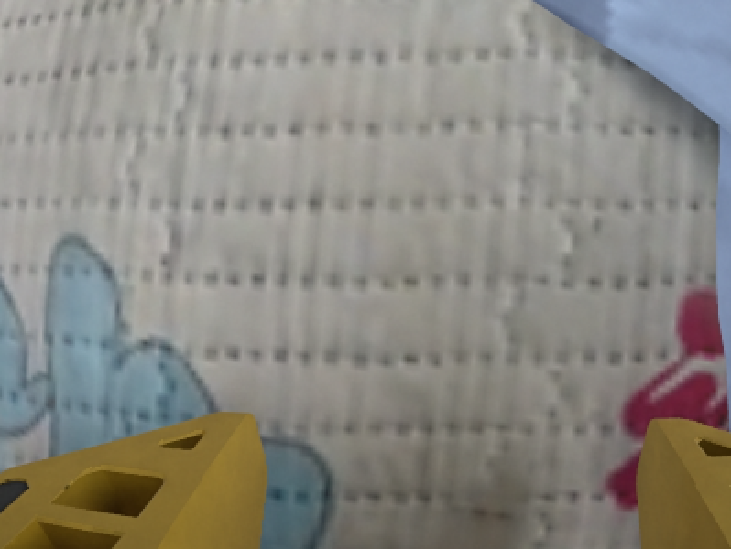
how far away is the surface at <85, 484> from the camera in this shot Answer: 7.4cm
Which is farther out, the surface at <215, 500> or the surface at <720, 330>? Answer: the surface at <720, 330>
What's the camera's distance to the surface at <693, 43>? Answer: 9.5cm
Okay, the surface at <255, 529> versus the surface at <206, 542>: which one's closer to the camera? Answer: the surface at <206, 542>
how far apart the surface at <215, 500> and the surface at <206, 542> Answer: 0.6cm
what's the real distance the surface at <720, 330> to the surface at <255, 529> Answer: 8.0cm
